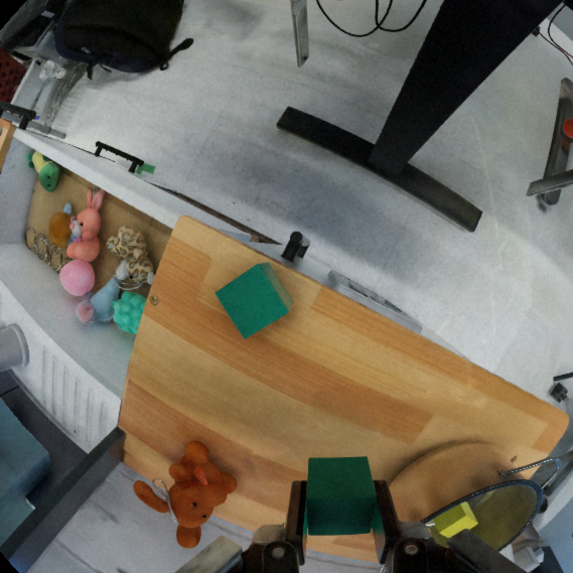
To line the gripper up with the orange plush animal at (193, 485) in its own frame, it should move 9.7 centimeters left and 4.4 centimeters down.
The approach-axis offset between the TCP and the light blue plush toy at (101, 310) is 14.5 centimeters.
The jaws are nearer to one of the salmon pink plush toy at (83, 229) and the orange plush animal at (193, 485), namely the orange plush animal.
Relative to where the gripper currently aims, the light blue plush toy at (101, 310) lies 25.4 centimeters left and 5.7 centimeters up.
